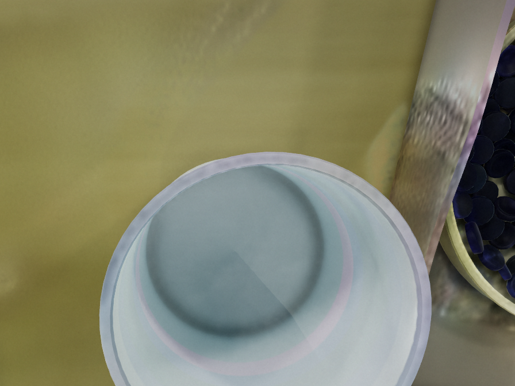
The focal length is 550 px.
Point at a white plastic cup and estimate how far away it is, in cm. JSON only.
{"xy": [326, 262], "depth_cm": 31.3}
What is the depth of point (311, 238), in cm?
32.1
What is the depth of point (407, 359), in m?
0.20
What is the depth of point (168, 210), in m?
0.31
